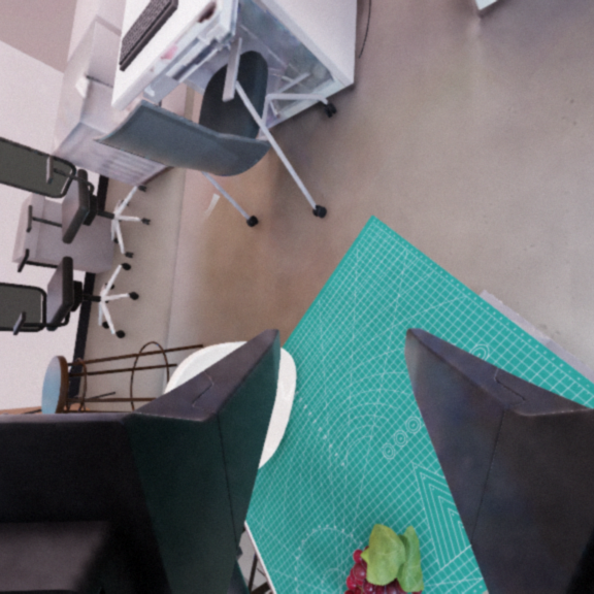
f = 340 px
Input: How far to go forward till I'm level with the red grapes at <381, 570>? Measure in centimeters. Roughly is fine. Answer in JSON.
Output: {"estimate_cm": 15}
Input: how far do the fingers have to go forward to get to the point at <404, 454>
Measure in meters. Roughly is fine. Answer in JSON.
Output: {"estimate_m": 0.26}
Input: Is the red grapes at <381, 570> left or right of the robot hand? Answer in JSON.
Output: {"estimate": "right"}
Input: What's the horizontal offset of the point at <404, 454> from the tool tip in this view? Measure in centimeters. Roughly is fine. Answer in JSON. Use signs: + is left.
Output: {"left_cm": -11}
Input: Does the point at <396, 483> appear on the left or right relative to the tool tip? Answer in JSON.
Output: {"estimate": "right"}
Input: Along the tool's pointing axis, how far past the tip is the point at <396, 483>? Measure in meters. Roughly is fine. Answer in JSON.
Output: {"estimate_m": 0.24}
